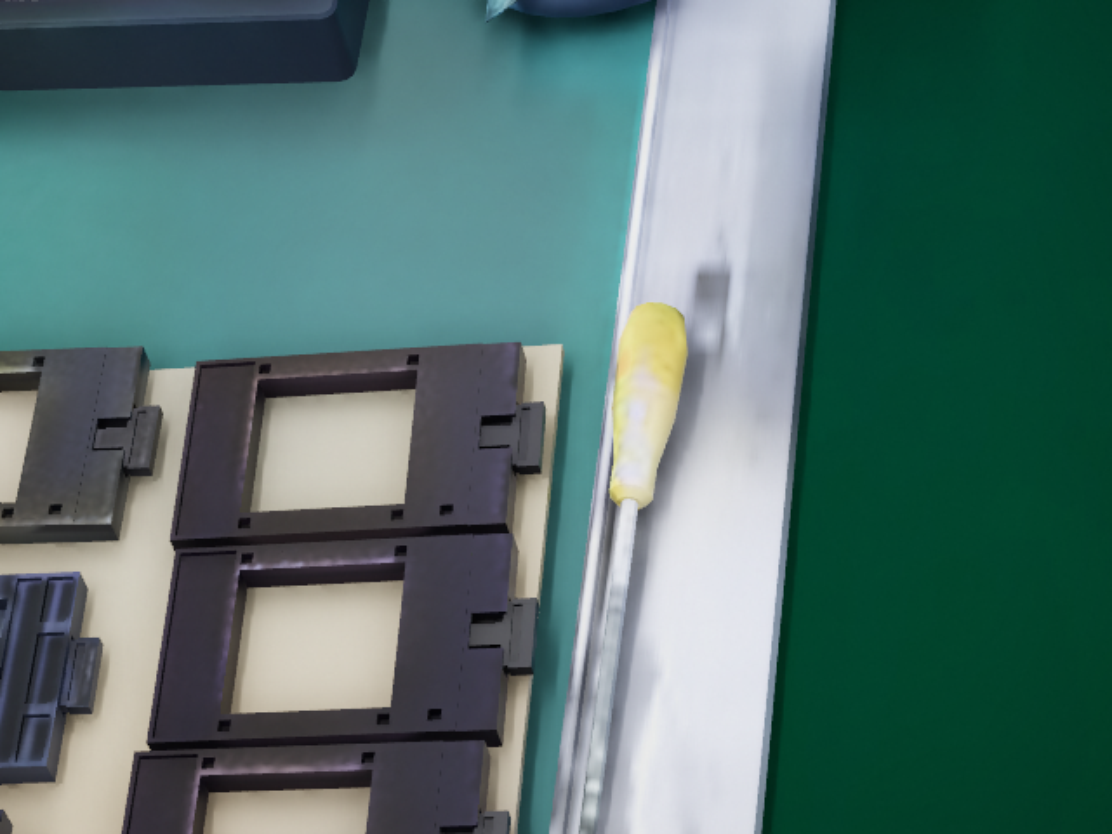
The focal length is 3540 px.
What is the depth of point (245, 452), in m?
0.836
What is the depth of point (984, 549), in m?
0.809
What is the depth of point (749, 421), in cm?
83.1
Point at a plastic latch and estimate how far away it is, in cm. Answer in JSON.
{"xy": [89, 668], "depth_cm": 81.0}
